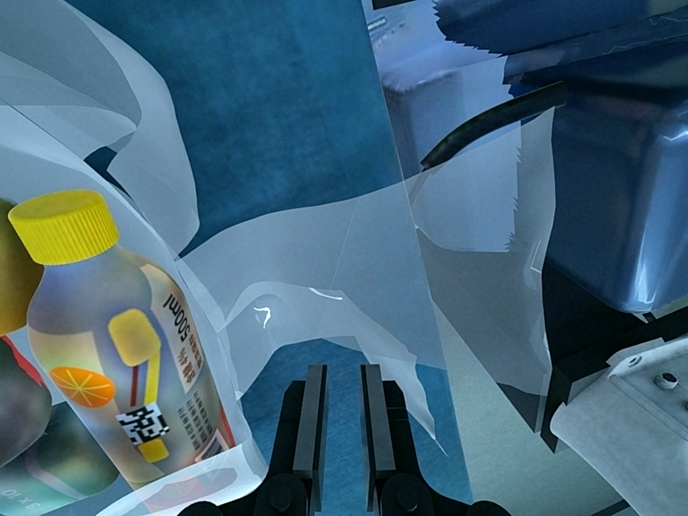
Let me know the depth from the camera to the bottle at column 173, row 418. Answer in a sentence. In camera coordinates, the bottle at column 173, row 418 has a depth of 16.7 centimetres.
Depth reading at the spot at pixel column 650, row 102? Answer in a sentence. In this image, the depth of the spot at pixel column 650, row 102 is roughly 21.8 centimetres.
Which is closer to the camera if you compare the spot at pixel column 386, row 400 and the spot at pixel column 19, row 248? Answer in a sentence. Between the spot at pixel column 19, row 248 and the spot at pixel column 386, row 400, the nearer to the camera turns out to be the spot at pixel column 386, row 400.
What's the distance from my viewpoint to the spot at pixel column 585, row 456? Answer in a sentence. The distance between the lens and the spot at pixel column 585, row 456 is 36.9 centimetres.
